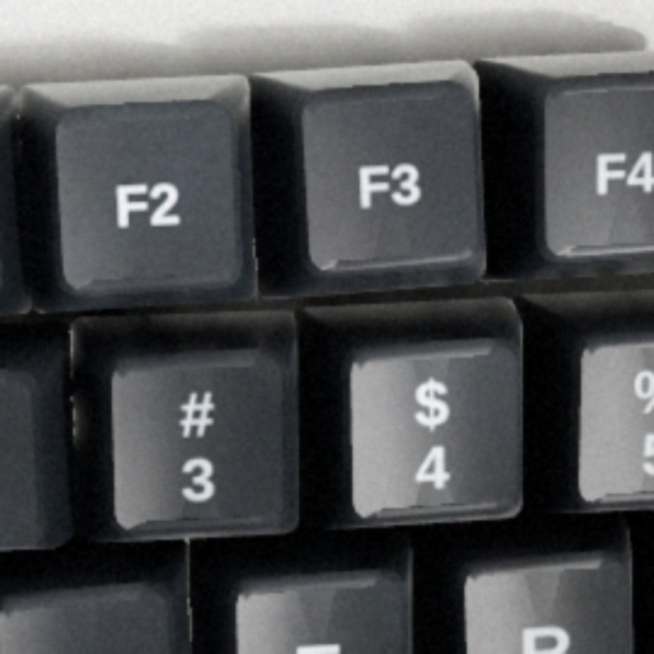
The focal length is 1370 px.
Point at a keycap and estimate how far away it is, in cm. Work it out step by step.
Pixel: (392, 438)
Endpoints: (407, 301), (413, 524)
Apparent size = √((413 − 407)² + (524 − 301)²) = 223 px
Actual size ≈ 1.8 cm
Distance = focal length × actual size ÷ apparent size = 1370 × 1.8 ÷ 223 = 11.1 cm
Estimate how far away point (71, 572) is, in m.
0.105
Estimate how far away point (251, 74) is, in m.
0.111
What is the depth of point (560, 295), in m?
0.111
